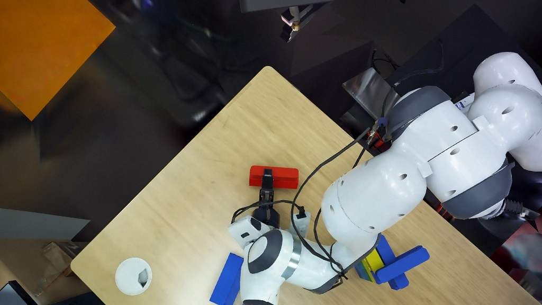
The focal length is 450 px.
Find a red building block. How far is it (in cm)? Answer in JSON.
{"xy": [283, 176], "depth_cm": 113.5}
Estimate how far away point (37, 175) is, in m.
1.97
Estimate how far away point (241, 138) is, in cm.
122.8
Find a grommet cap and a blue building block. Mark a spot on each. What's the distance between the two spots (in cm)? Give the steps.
Grommet cap: pixel (131, 285), depth ~ 114.2 cm
Blue building block: pixel (419, 252), depth ~ 97.2 cm
Offset in the image plane ~ 69.1 cm
Depth offset = 114.2 - 97.2 = 17.0 cm
Distance = sqrt(offset in the image plane**2 + depth offset**2) = sqrt(69.1**2 + 17.0**2) = 71.2 cm
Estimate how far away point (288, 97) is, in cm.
125.5
